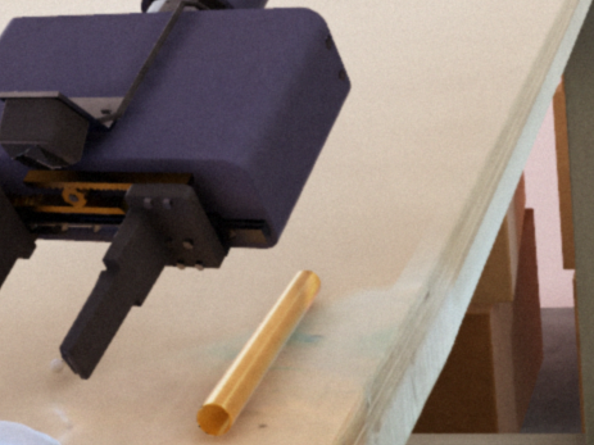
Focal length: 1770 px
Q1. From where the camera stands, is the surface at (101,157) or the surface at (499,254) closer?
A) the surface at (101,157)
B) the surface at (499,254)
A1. A

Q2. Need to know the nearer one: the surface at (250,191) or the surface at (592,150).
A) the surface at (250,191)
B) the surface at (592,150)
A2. A

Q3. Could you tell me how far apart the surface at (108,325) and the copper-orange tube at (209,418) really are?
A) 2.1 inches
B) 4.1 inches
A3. A

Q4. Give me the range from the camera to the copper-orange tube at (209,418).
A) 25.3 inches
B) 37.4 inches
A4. A

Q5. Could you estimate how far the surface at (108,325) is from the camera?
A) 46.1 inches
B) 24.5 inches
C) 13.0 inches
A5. B

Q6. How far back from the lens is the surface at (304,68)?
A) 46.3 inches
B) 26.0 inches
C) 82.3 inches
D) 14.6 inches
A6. B

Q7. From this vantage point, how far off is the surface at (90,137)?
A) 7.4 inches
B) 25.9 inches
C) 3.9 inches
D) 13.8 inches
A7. B

